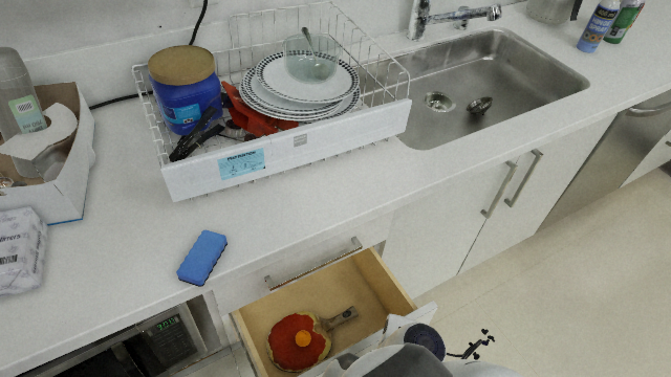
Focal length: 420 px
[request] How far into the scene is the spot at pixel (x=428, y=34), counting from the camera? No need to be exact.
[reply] About 1.4 m from the camera.
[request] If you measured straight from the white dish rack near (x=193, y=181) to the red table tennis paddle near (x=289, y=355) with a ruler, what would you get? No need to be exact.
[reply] They're about 0.5 m apart.
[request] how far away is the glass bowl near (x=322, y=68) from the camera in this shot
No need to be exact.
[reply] It's roughly 1.0 m from the lens.
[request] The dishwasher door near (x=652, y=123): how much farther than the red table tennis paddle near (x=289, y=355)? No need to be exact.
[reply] Close to 0.5 m.
